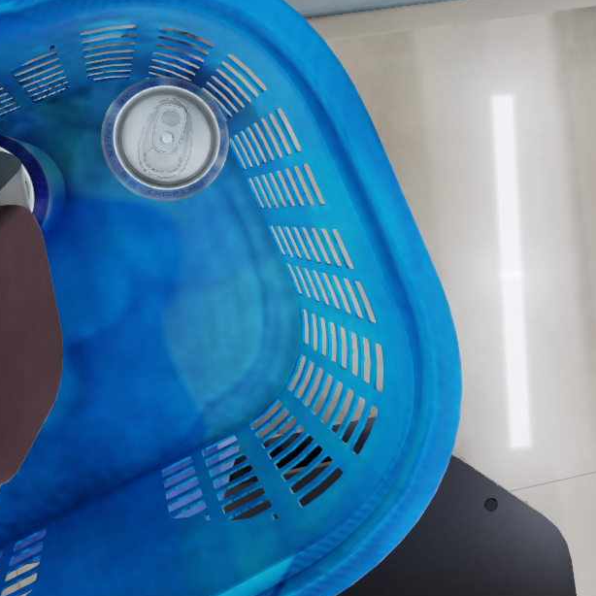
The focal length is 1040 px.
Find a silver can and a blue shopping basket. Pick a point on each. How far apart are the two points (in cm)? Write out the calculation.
Silver can: at (159, 123), depth ~ 53.3 cm
Blue shopping basket: at (167, 357), depth ~ 69.5 cm
Gap in the image plane ~ 14.4 cm
Depth gap = 69.5 - 53.3 = 16.2 cm
Total distance = sqrt(gap in the image plane**2 + depth gap**2) = sqrt(14.4**2 + 16.2**2) = 21.7 cm
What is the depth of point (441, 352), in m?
0.49
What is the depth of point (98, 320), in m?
0.68
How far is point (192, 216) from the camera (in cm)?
69.6
